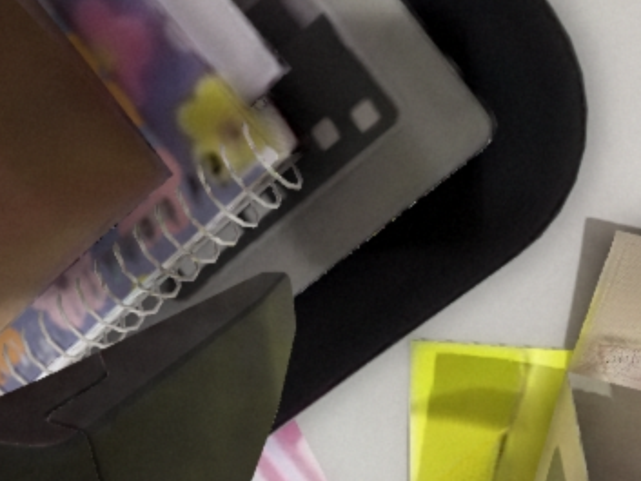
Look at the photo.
Tell me the distance from the camera to the spot at pixel [200, 452]. Answer in cm. Round it. Don't use digits.
Eight centimetres.

Tell me the distance from the camera to the spot at pixel [516, 405]. Answer in cm. Round it. Don't use digits.
Twenty-one centimetres.

Tell me the distance from the camera to the spot at pixel [542, 456]. Answer in cm. Round it. Don't use digits.
Twenty-one centimetres.

Tell me the distance from the camera to the yellow sticky notes at [465, 405]. Answer in cm. Round it. Don't use digits.
Twenty-two centimetres.

Tell me the distance from the camera to the purple flowered spiral notebook at [173, 22]. Answer in cm. Round it. Don't use digits.
Seventeen centimetres.

